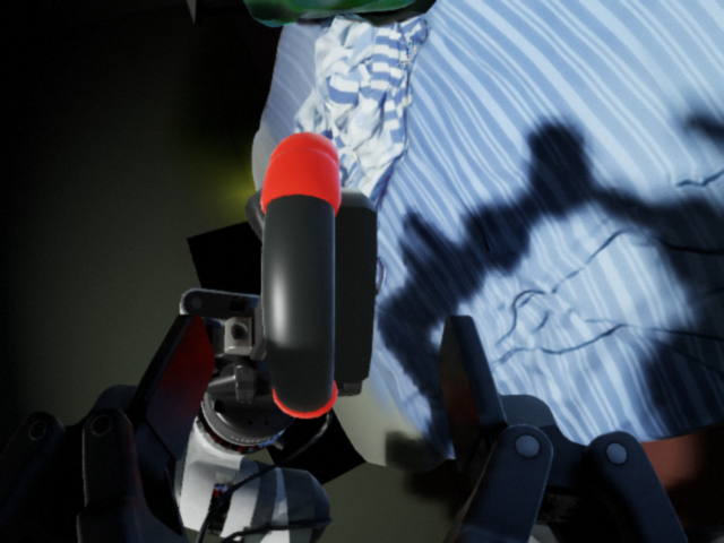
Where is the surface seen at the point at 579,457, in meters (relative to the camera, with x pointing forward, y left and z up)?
(0.055, -0.044, -0.037)

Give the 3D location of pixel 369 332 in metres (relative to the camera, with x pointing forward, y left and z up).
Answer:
(0.107, -0.002, -0.018)

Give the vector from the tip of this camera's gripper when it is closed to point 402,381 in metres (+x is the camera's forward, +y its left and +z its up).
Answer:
(0.689, -0.106, -0.241)

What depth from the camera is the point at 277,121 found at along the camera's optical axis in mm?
989

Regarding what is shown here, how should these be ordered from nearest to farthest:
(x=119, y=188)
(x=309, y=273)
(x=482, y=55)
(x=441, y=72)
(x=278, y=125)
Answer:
(x=309, y=273)
(x=482, y=55)
(x=441, y=72)
(x=278, y=125)
(x=119, y=188)

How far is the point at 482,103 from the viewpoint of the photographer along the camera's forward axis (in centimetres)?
41.1

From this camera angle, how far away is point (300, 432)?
1274 millimetres

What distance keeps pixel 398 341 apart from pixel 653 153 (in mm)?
631

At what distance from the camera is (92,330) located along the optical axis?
3.947 ft

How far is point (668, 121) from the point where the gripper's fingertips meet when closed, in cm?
36.5

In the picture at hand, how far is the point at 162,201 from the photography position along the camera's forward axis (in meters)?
1.570

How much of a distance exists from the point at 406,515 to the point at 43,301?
1902 mm

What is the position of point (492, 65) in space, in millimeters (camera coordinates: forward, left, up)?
(378, -167, 264)

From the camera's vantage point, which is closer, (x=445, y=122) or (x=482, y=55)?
(x=482, y=55)

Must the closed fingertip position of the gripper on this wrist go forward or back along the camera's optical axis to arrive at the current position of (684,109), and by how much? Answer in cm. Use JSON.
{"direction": "forward", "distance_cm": 10.2}

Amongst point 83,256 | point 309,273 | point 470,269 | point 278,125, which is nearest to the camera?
point 309,273

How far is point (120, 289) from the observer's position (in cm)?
132.5

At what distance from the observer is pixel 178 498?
0.838ft

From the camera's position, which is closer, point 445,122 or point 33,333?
point 445,122

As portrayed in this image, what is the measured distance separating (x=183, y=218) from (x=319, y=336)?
1742mm

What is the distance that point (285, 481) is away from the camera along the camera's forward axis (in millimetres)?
317

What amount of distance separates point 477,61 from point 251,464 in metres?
0.555

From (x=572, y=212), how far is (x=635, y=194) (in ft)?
0.288

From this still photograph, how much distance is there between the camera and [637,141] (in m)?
0.263

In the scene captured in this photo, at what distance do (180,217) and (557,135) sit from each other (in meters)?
1.661

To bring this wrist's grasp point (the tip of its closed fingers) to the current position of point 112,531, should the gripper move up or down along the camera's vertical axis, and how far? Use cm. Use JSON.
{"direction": "down", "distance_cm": 2.4}

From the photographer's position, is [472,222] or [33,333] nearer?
[472,222]
